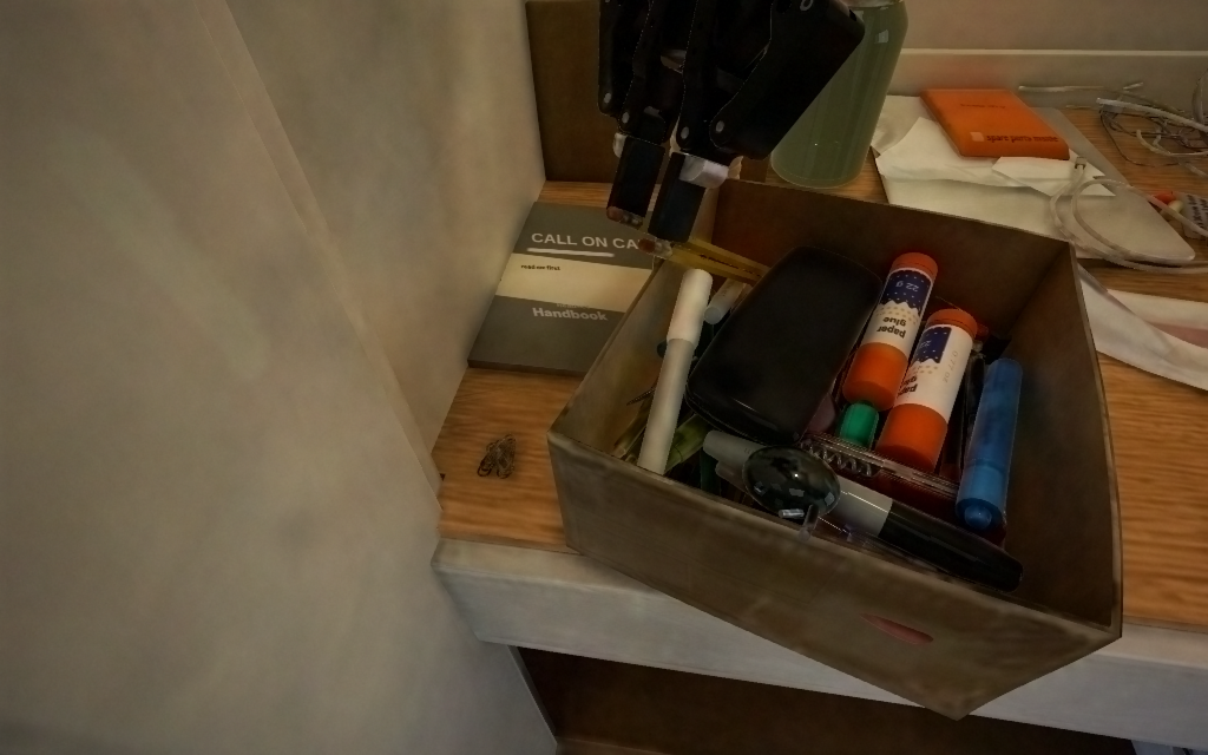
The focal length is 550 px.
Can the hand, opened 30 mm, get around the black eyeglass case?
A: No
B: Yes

A

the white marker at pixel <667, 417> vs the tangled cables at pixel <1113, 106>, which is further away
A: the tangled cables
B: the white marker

A

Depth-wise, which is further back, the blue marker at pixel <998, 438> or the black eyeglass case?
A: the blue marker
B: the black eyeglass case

B

